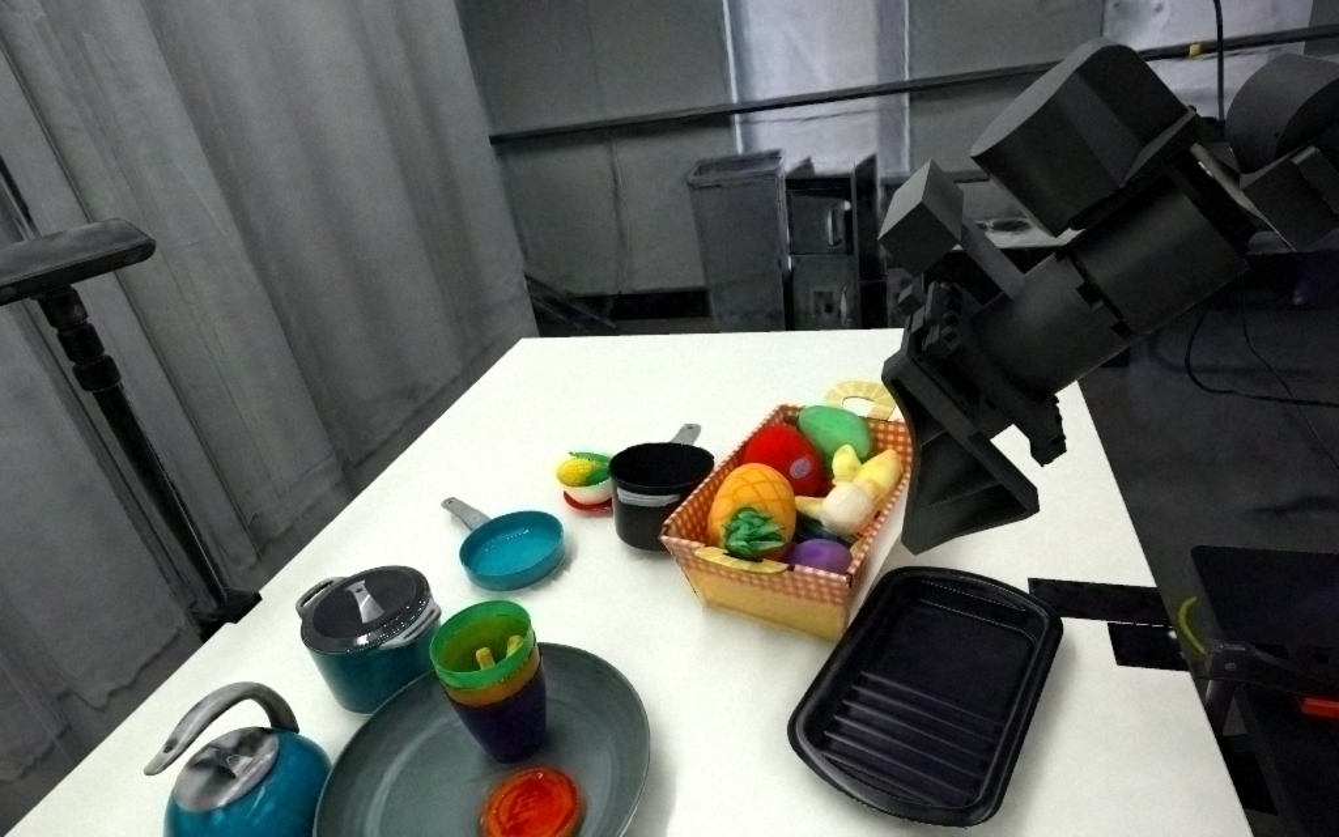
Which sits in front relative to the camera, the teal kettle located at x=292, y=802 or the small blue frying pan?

The teal kettle.

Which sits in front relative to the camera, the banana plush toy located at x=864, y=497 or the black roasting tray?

The black roasting tray.

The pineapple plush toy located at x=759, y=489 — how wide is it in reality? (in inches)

Roughly 3.0 in.

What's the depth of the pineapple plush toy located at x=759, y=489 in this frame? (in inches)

Roughly 27.6 in.

